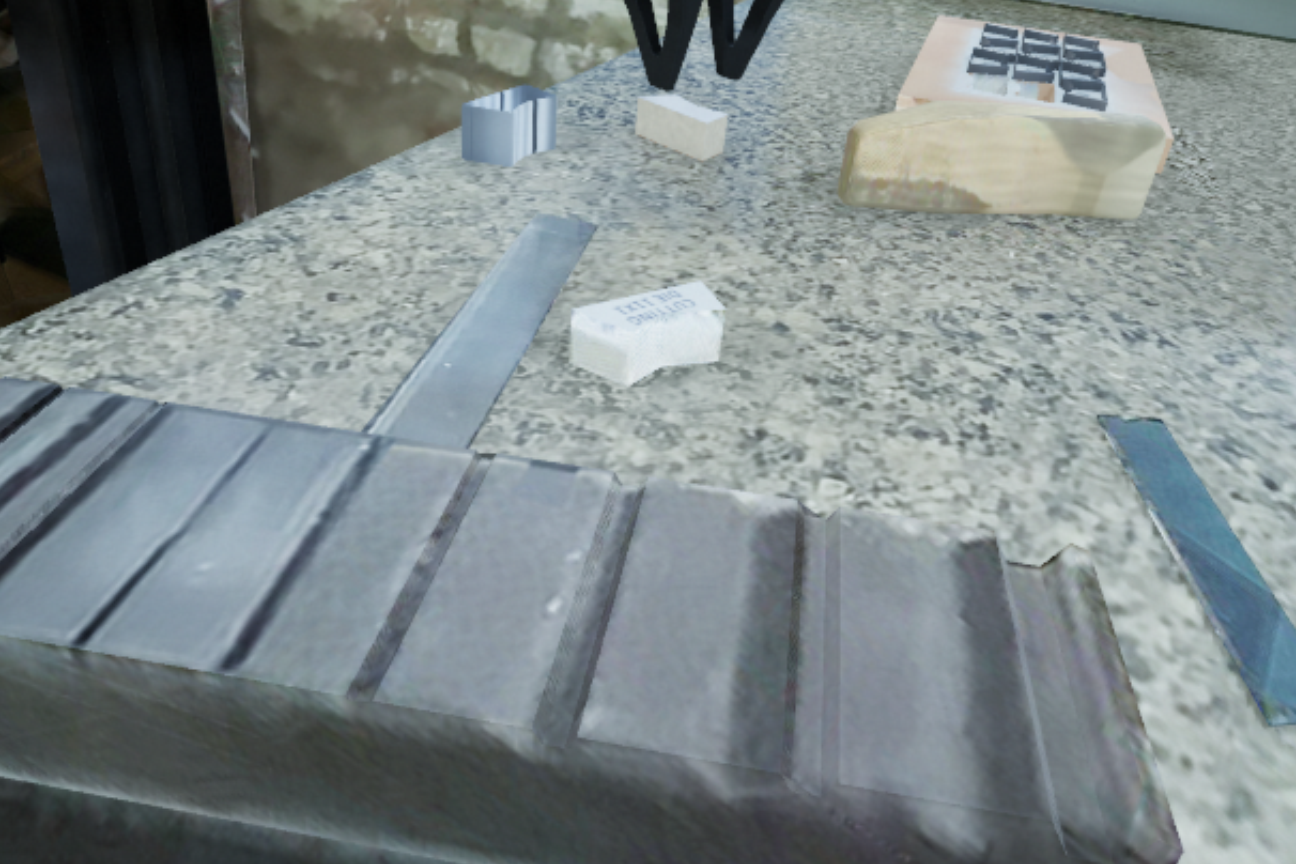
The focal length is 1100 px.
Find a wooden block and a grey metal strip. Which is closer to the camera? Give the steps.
Wooden block: pixel (1055, 178), depth ≈ 48.3 cm
Grey metal strip: pixel (525, 296), depth ≈ 37.4 cm
Depths: 37.4 < 48.3
Closer: grey metal strip
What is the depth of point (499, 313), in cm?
36.1
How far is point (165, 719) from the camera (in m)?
0.131
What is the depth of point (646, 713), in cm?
12.6
